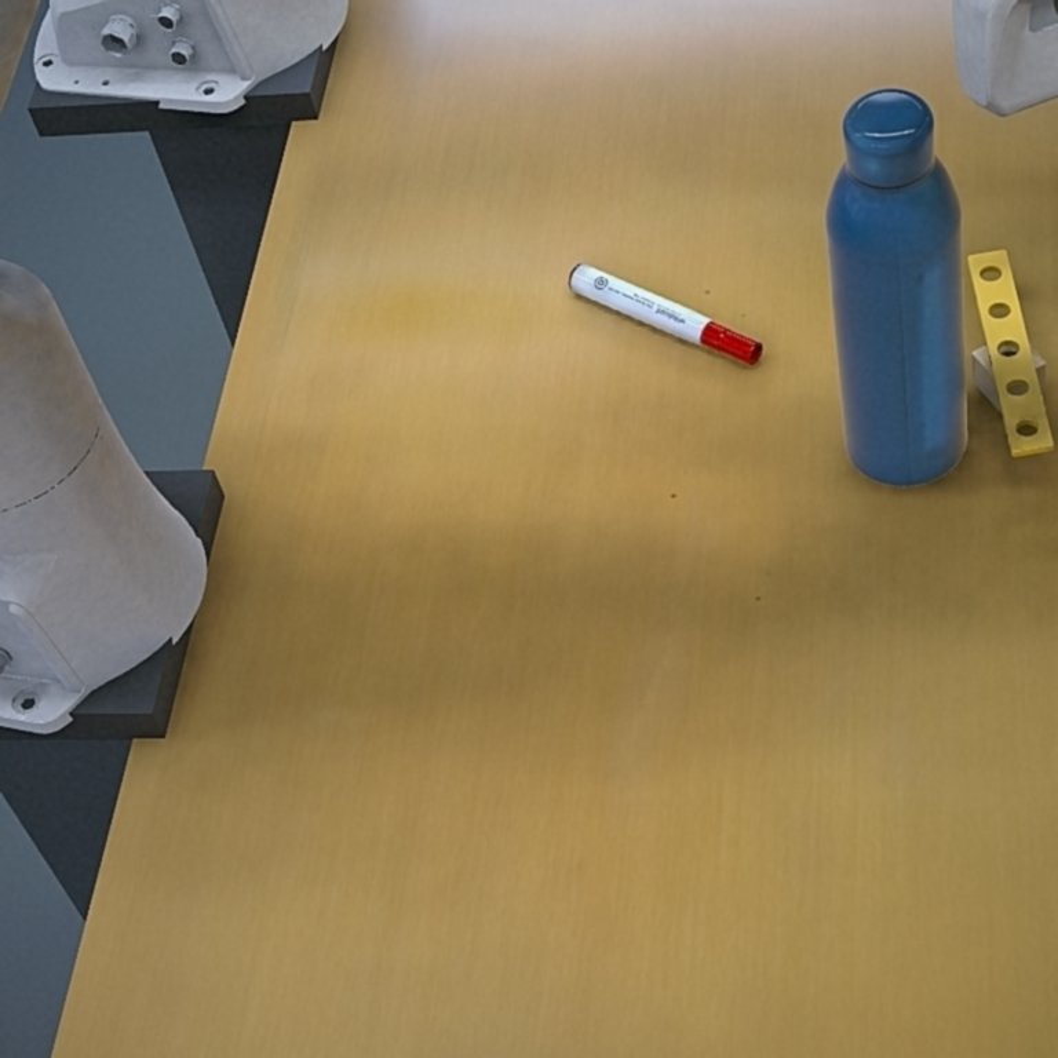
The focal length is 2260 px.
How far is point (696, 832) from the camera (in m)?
1.139
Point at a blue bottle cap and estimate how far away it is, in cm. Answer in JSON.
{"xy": [898, 130], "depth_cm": 107.6}
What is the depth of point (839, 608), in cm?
121.1
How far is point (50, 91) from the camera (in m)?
1.565
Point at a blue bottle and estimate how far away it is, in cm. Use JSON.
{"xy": [914, 412], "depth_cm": 120.3}
